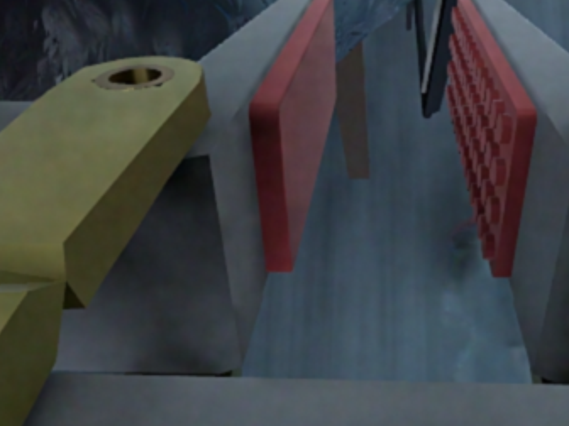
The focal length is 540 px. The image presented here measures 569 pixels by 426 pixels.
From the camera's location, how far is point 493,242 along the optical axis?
0.195 feet

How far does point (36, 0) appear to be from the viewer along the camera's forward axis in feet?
0.916

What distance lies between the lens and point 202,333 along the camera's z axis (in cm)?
5.3

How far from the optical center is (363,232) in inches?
34.13

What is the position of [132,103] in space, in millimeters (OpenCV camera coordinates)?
(-10, -8, 41)

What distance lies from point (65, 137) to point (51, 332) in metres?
0.015

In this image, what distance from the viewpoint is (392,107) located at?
2.988 ft

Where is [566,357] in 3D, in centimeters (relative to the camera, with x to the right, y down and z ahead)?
(2.6, 1.4, 4.8)

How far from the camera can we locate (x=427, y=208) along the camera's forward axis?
2.812 ft

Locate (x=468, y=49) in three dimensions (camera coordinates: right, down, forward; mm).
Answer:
(27, -24, 74)

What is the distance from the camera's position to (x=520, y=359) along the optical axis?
0.778 m

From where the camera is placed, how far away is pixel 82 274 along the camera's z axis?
2.8 centimetres

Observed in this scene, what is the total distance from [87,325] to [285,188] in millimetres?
22

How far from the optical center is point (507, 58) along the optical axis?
2.42 inches
